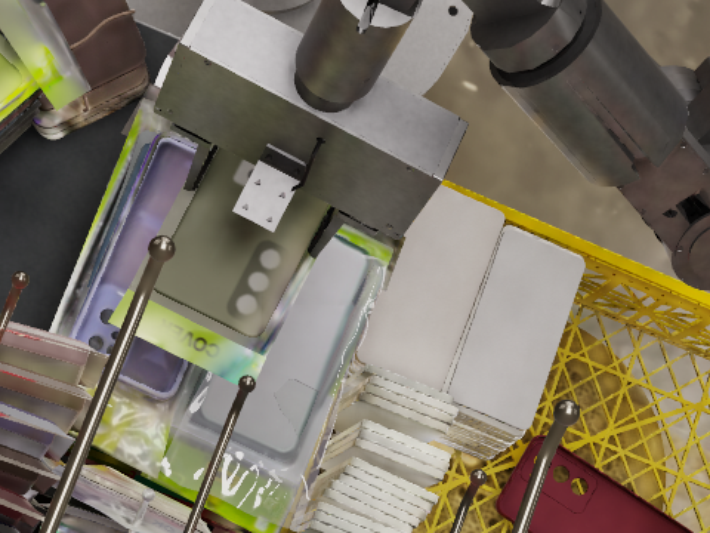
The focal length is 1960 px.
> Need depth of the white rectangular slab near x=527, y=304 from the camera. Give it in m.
1.552 m
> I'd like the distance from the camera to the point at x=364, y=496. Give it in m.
1.464 m
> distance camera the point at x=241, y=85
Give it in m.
1.086 m
